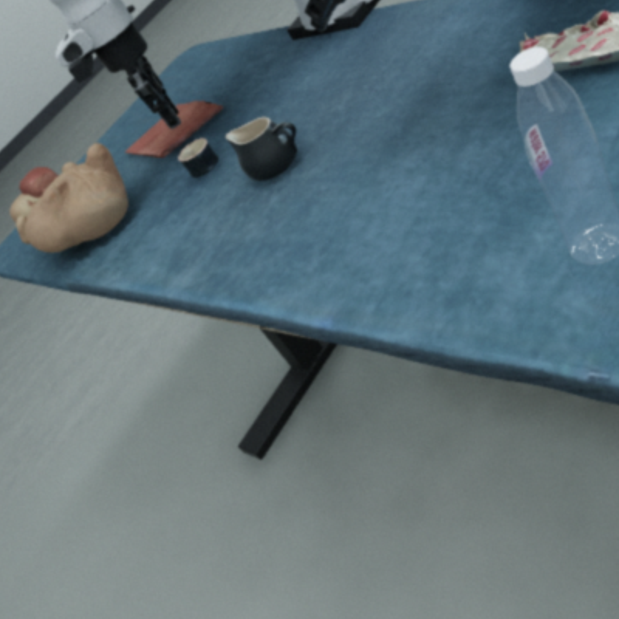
Relative to the camera, is the black pitcher at (260, 161) farther off than the clear plastic water bottle at (588, 214)?
(A) No (B) Yes

(B) Yes

distance from camera to the snack packet at (584, 50)?
(A) 0.93 m (B) 0.20 m (C) 0.09 m (D) 0.43 m

(A) 0.93 m

How much more distant from the viewpoint is the folded salmon-red cloth at (167, 143) than the surface at (251, 191)?
(A) 0.45 m (B) 0.76 m (C) 0.16 m (D) 0.27 m

(D) 0.27 m

Camera distance of the tan plush toy at (41, 201)?
(A) 2.48 m (B) 1.26 m (C) 0.64 m (D) 0.33 m

(B) 1.26 m

How far is the surface at (186, 415) from me, looking through this camera?
(A) 2.12 m (B) 3.01 m

(A) 2.12 m

